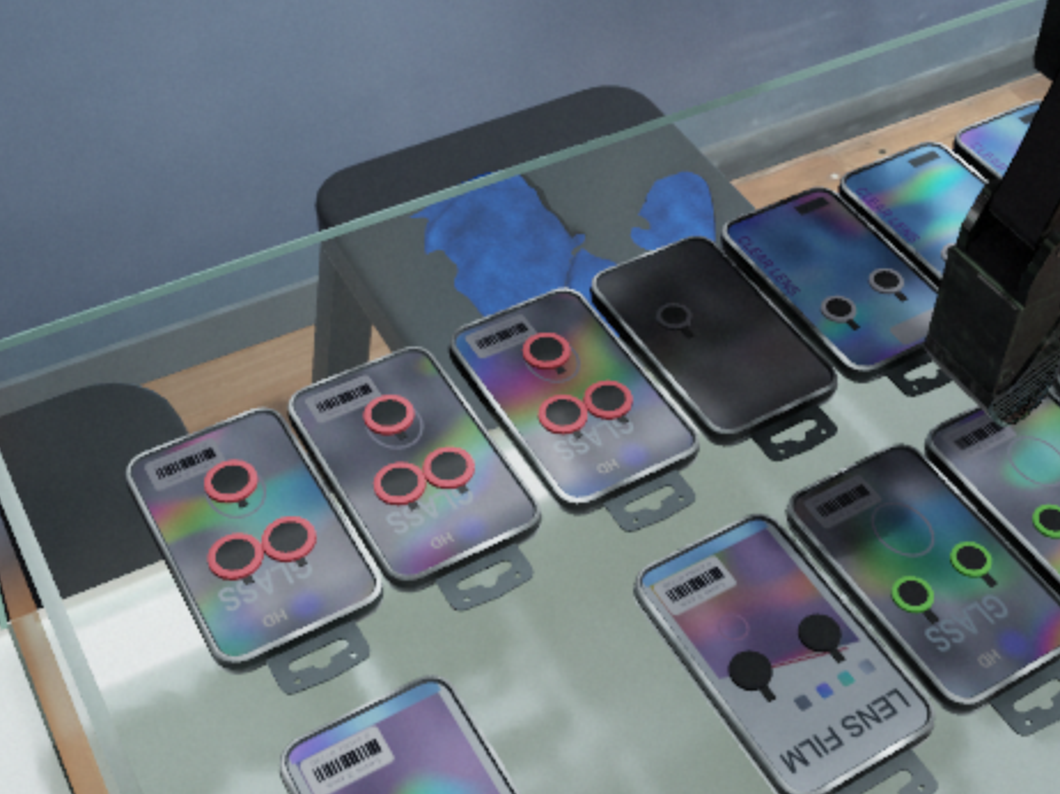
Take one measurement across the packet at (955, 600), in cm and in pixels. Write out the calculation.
True span ≈ 10.6 cm
Edge pixels: (843, 468), (1058, 720)
Span in the image = √((1058 − 843)² + (720 − 468)²) = 331 px
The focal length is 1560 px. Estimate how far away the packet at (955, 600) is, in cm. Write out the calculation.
Distance = focal length × true span ÷ span in the image = 1560 × 10.6 ÷ 331 = 50.0 cm
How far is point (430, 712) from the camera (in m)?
0.455
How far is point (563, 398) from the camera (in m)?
0.541
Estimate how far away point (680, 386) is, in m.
0.548
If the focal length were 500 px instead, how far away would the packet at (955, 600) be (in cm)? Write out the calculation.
Distance = focal length × true span ÷ span in the image = 500 × 10.6 ÷ 331 = 16.0 cm
